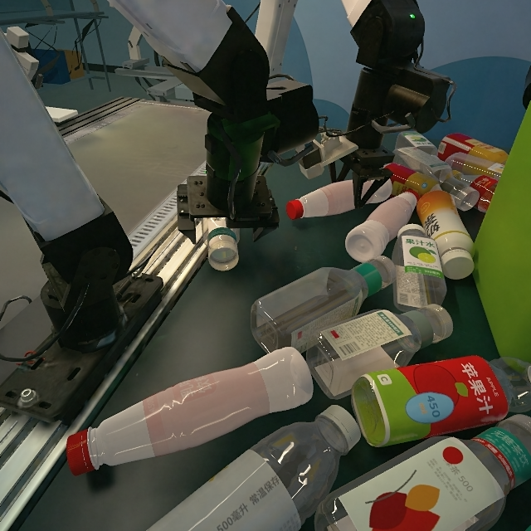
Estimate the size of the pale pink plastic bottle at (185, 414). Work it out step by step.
Actual span ≈ 19.0 cm
Edges: (88, 453), (308, 366)
Span in pixels = √((308 − 88)² + (453 − 366)²) = 237 px
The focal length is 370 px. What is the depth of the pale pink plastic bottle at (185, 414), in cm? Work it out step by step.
Depth = focal length × actual span ÷ span in pixels = 370 × 19.0 ÷ 237 = 29.7 cm
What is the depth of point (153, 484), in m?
0.30
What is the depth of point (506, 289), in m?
0.42
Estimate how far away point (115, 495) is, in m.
0.29
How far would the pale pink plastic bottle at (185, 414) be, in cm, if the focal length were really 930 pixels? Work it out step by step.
Depth = focal length × actual span ÷ span in pixels = 930 × 19.0 ÷ 237 = 74.6 cm
